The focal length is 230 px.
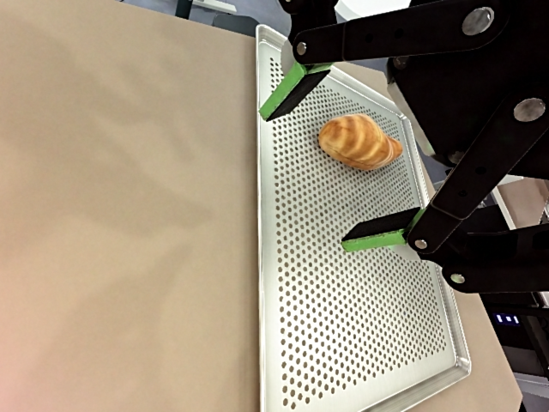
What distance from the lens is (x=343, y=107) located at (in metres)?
0.335

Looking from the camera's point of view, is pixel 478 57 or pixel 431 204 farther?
pixel 431 204

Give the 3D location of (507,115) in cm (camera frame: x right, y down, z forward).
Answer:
(6.2, -2.4, 6.2)

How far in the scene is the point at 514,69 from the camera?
0.200 ft

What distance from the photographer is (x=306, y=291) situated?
0.213 meters

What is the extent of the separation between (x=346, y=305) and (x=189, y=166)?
0.202m

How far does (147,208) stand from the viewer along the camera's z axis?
16.4 cm

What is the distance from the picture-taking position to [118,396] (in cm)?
13.0

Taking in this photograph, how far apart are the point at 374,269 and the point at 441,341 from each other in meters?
0.148

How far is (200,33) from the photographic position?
23.3cm

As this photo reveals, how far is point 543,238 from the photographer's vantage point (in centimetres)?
8.5

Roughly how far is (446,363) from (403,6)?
2.641ft

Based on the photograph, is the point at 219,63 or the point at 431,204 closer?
the point at 431,204

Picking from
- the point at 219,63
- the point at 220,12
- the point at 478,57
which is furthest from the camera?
the point at 220,12

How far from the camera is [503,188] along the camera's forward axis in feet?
3.417

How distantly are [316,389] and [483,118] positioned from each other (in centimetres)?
21.8

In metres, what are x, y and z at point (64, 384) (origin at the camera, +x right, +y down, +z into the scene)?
(-0.110, 0.094, 0.121)
